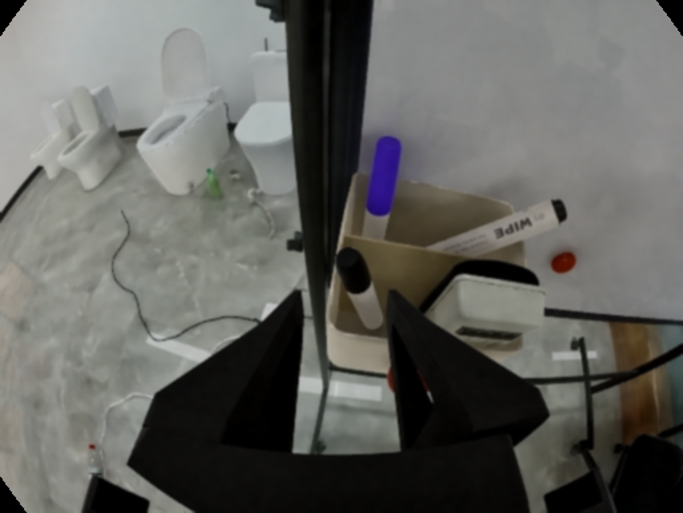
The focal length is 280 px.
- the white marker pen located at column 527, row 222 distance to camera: 14.0cm
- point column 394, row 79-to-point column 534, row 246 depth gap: 8.0cm
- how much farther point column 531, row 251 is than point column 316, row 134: 6.2cm
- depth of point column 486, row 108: 12.8cm
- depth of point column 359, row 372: 66.3cm
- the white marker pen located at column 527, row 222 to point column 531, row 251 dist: 9.7cm
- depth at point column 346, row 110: 14.4cm
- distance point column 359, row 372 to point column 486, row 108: 65.3cm
